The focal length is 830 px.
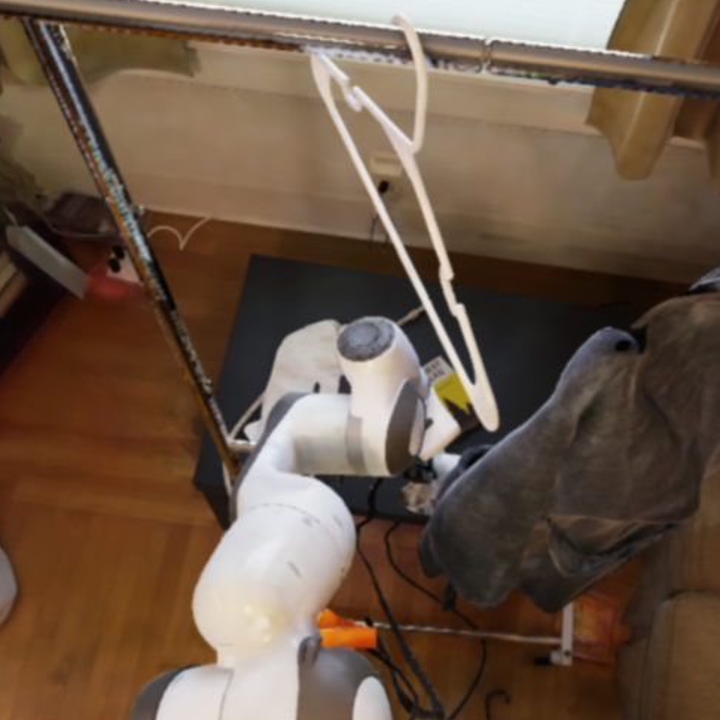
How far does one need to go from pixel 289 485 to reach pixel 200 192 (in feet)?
5.94

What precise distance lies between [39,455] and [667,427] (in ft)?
6.13

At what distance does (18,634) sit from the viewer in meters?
1.99

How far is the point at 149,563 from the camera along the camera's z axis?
6.761 feet

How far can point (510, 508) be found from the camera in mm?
843

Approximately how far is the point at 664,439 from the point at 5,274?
2.01 meters

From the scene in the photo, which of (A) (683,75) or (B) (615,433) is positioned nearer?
(A) (683,75)

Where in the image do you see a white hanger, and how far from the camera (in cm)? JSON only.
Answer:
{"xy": [490, 412], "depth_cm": 66.1}

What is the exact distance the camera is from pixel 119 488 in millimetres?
2152

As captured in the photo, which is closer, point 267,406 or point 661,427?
point 661,427

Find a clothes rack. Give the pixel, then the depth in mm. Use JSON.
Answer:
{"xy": [61, 76], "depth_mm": 628}

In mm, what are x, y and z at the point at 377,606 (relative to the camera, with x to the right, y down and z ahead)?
(42, 610, 2000)

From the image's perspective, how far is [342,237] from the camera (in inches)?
98.52

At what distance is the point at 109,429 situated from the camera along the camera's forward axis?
222.9 centimetres

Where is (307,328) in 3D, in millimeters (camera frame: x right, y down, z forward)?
(-112, -66, 1800)

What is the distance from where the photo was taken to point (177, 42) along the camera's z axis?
172.0 cm

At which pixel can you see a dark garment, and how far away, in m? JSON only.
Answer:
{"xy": [589, 464], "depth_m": 0.688}

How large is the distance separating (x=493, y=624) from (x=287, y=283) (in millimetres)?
958

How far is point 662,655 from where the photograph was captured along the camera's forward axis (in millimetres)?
1529
